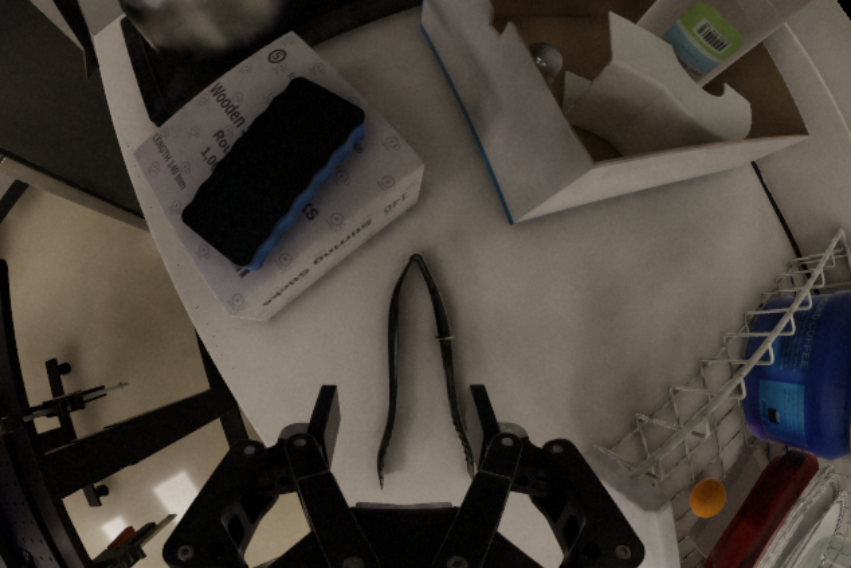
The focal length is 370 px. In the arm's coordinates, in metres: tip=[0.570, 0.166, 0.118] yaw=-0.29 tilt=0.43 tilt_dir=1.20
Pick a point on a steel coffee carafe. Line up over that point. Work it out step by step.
Steel coffee carafe: at (208, 3)
Going straight down, the gripper lands at: (397, 372)
Offset right in the picture ≈ -0.139 m
Offset up in the picture ≈ 0.262 m
Picture right, in the arm's axes = (cos(yaw), sin(yaw)) = (cos(-0.29), sin(-0.29)) = (0.958, -0.286)
Picture up, in the arm's axes = (-sin(yaw), cos(yaw)) = (0.286, 0.958)
Move = offset right * picture right + offset up * picture up = -0.139 * (0.958, -0.286) + 0.262 * (0.286, 0.958) = (-0.058, 0.291) m
Goal = tip + move = (0.570, 0.166) + (-0.058, 0.291) = (0.512, 0.457) m
Length of the move = sqrt((-0.058)^2 + 0.291^2) = 0.297 m
Lined up before the move (within 0.02 m)? 0.297 >= 0.02, so no
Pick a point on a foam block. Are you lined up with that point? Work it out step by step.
Foam block: at (267, 157)
Going straight down, the gripper lands at: (397, 372)
Offset right in the picture ≈ -0.071 m
Offset up in the picture ≈ 0.121 m
Picture right, in the arm's axes = (cos(yaw), sin(yaw)) = (cos(-0.29), sin(-0.29)) = (0.958, -0.286)
Picture up, in the arm's axes = (-sin(yaw), cos(yaw)) = (0.286, 0.958)
Move = offset right * picture right + offset up * picture up = -0.071 * (0.958, -0.286) + 0.121 * (0.286, 0.958) = (-0.033, 0.136) m
Goal = tip + move = (0.570, 0.166) + (-0.033, 0.136) = (0.537, 0.302) m
Length of the move = sqrt((-0.033)^2 + 0.136^2) = 0.140 m
Lined up (within 0.02 m)? 0.140 >= 0.02, so no
